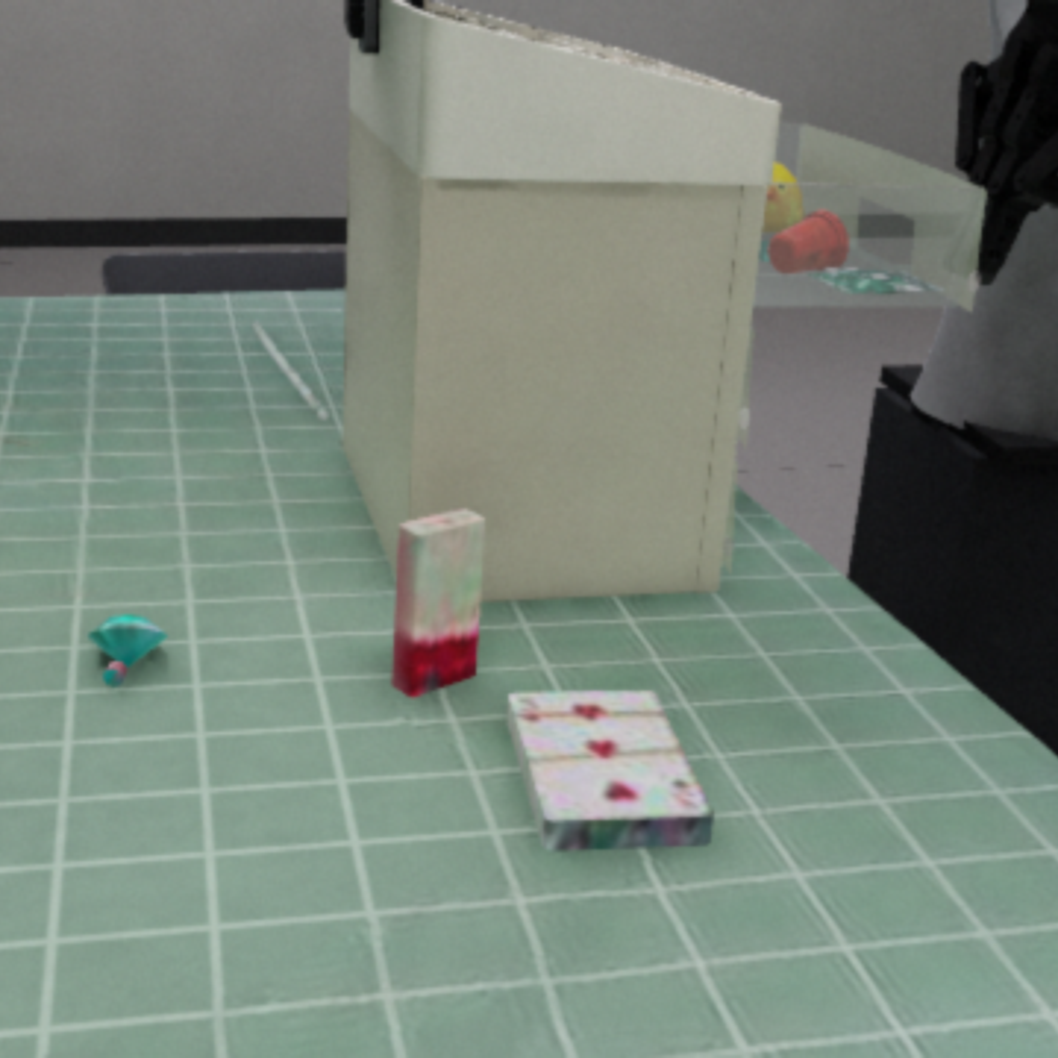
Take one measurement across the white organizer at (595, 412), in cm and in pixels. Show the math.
Real size ≈ 23.5 cm
Opposite edges: (552, 599), (688, 70)
Size in pixels = sqrt((688 - 552)^2 + (599 - 70)^2) = 546 px
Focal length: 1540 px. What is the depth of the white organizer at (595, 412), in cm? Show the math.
Distance from the camera = focal length * real size / size in pixels = 1540 * 23.5 / 546 = 66.3 cm
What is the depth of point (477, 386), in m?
0.654
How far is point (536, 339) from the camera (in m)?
0.652
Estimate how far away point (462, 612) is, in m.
0.613
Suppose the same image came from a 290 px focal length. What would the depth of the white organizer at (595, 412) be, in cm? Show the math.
Distance from the camera = focal length * real size / size in pixels = 290 * 23.5 / 546 = 12.5 cm
